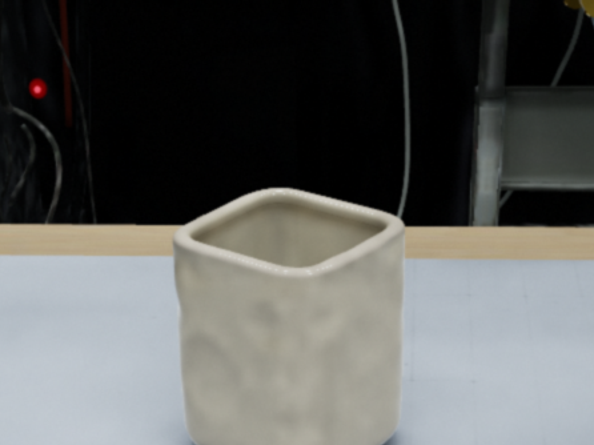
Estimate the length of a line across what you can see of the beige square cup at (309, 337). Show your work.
True span ≈ 9.8 cm
Edges: (178, 337), (403, 337)
Span in the image = 403 - 178 = 225 px
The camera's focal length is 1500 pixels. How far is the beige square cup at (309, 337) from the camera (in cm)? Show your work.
Distance = focal length * true span / span in the image = 1500 * 9.8 / 225 = 65.3 cm
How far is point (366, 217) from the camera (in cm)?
65.5
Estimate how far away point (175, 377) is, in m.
0.758
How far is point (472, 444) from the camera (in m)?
0.683
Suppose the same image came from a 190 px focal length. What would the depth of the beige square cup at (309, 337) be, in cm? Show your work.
Distance = focal length * true span / span in the image = 190 * 9.8 / 225 = 8.3 cm
